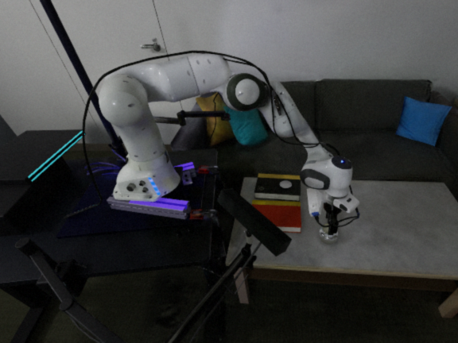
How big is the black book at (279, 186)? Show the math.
True size ≈ 23.7 cm
Edge pixels: (256, 185), (300, 188)
Apparent size = √((300 - 256)² + (188 - 185)²) = 44 px
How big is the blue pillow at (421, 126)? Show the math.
True size ≈ 25.8 cm
Edge pixels: (418, 141), (427, 102)
Apparent size = √((427 - 418)² + (141 - 102)²) = 40 px
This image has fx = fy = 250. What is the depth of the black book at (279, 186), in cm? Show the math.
Distance from the camera = focal length × true size / apparent size = 250 × 23.7 / 44 = 134.7 cm
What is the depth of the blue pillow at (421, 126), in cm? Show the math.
Distance from the camera = focal length × true size / apparent size = 250 × 25.8 / 40 = 161.2 cm
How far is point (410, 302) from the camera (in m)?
1.296
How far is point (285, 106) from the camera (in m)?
0.764
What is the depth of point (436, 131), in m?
1.602
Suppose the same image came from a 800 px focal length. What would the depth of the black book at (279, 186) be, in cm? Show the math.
Distance from the camera = focal length × true size / apparent size = 800 × 23.7 / 44 = 430.9 cm
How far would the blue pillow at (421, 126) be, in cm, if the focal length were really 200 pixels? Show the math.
Distance from the camera = focal length × true size / apparent size = 200 × 25.8 / 40 = 129.0 cm
